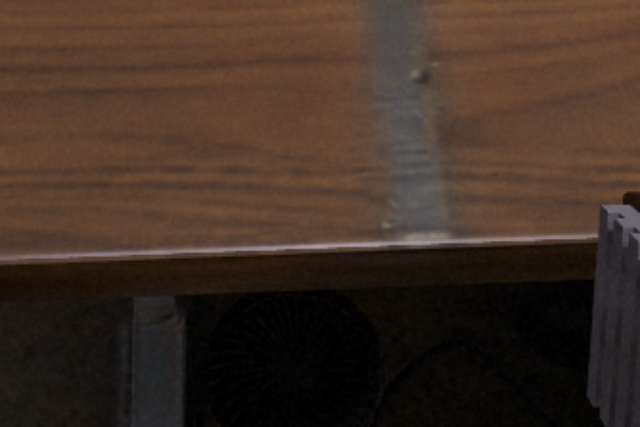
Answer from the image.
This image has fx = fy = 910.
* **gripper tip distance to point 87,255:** 0.148 m.
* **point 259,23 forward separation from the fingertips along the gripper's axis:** 0.195 m.
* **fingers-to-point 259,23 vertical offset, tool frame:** Up: 0.004 m.
